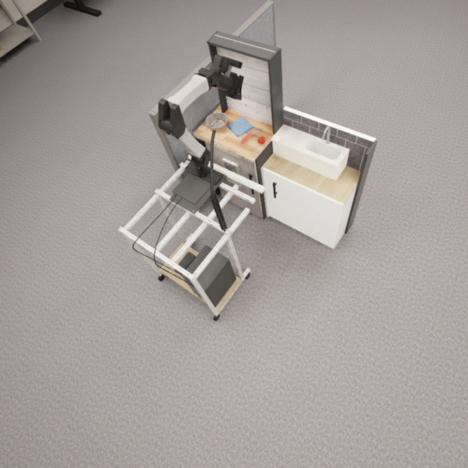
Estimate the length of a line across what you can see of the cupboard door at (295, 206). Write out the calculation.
True span ≈ 45.8 cm
Edge pixels: (265, 193), (338, 226)
Apparent span = sqrt((338 - 265)^2 + (226 - 193)^2) = 80 px
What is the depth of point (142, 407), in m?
1.743
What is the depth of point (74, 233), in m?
2.375
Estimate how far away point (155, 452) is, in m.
1.635
